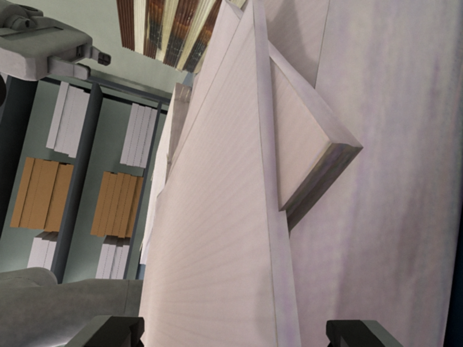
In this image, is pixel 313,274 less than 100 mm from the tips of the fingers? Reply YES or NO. YES.
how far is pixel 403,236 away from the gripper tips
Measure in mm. 113
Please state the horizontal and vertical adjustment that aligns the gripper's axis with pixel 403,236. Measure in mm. right 95, then up 20
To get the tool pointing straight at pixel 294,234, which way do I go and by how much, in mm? right 29, then up 26
